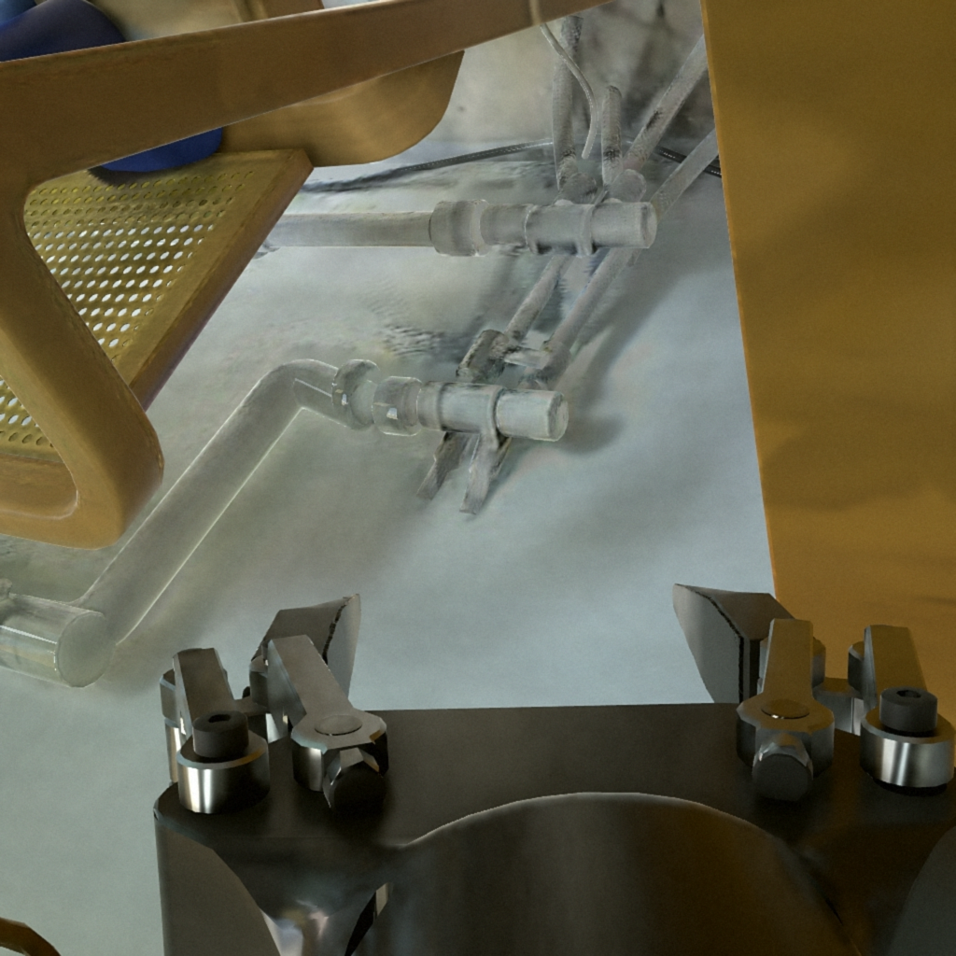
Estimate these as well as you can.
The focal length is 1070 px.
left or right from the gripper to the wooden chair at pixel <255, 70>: left
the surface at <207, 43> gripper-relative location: left: 137 mm / up: 187 mm / forward: 337 mm
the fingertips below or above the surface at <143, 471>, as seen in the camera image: below
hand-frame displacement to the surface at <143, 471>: left: 169 mm / down: 22 mm / forward: 299 mm
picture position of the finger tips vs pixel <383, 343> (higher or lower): lower
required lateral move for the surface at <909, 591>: right
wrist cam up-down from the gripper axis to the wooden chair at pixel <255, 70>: up: 180 mm
